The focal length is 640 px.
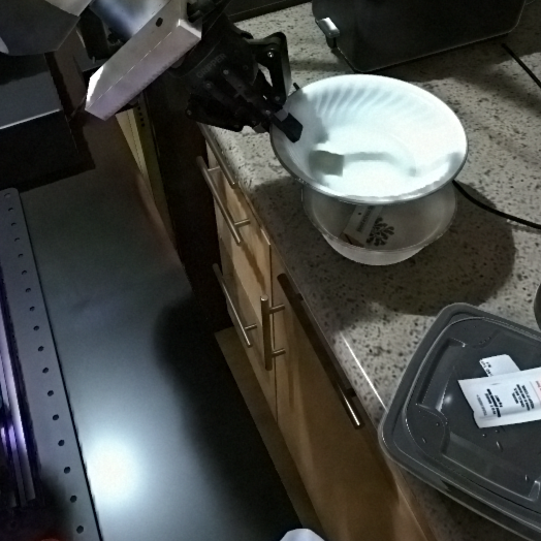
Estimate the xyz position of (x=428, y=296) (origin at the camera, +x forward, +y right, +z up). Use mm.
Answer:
(650, 152, -24)

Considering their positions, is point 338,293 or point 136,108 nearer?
point 338,293

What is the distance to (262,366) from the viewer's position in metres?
1.301

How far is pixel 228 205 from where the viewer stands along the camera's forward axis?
109.7 cm

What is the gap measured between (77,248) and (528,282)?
470mm

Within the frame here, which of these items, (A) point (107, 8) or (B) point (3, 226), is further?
(B) point (3, 226)

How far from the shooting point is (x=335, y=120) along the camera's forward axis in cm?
66.6

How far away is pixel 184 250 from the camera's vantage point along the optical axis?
132.5 centimetres

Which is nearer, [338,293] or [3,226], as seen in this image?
[338,293]

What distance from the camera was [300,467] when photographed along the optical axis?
1262 millimetres

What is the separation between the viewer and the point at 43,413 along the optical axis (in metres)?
0.579

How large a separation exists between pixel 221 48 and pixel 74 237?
0.292 meters

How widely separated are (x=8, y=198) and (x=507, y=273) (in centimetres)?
55.9

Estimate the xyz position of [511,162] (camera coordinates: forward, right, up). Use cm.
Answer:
(75.6, 27.3, 12.5)

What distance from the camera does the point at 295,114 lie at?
63.6cm

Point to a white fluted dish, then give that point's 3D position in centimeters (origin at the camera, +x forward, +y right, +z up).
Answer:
(376, 149), at (65.2, 10.5, 12.4)

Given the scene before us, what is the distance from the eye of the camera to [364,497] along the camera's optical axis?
0.861 metres

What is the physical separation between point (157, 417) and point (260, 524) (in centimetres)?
12.8
